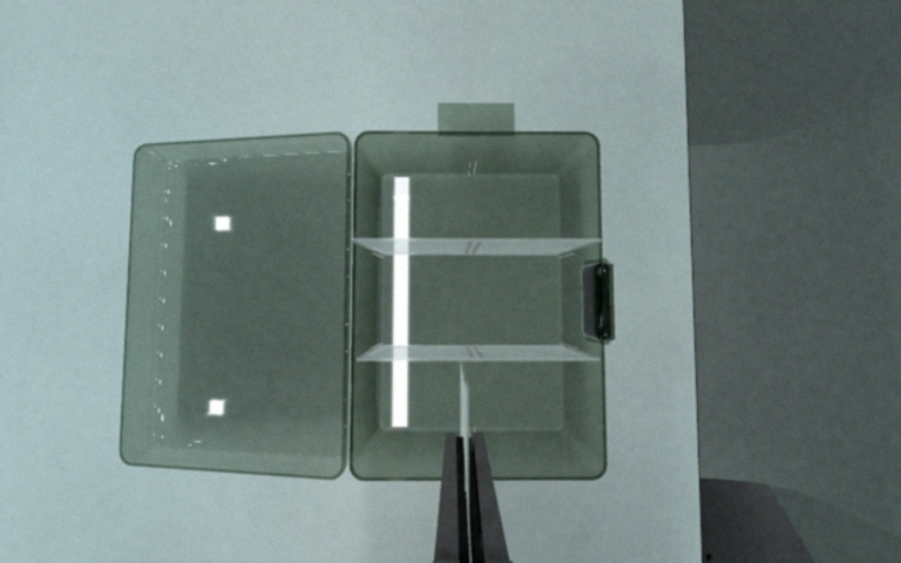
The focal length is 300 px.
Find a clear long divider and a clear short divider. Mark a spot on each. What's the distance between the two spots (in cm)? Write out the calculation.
Clear long divider: pixel (522, 355), depth ≈ 14.1 cm
Clear short divider: pixel (466, 416), depth ≈ 10.0 cm
Gap across the image ≈ 3.0 cm
Depth gap = 14.1 − 10.0 = 4.1 cm
Distance = √(gap across the image² + depth gap²) = √(3.0² + 4.1²) = 5.1 cm
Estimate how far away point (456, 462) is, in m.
0.11
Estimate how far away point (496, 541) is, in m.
0.08
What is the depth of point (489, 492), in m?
0.10
